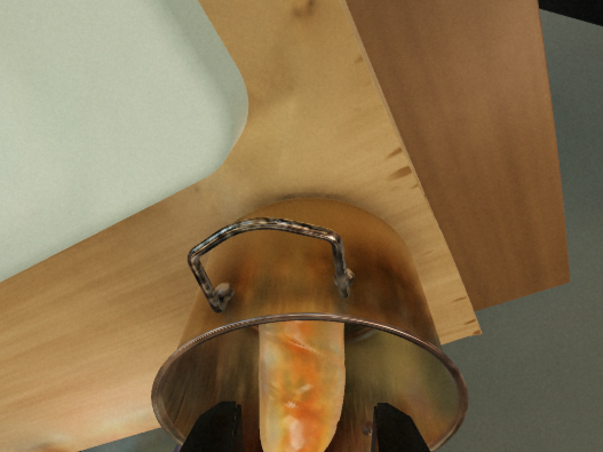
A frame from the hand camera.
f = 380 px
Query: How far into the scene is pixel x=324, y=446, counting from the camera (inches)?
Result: 5.8
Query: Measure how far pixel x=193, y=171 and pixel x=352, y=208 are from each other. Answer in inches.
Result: 3.8
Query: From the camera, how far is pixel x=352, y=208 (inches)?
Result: 5.6
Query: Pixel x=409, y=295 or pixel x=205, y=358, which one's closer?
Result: pixel x=409, y=295
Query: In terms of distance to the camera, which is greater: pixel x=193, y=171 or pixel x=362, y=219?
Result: pixel x=362, y=219
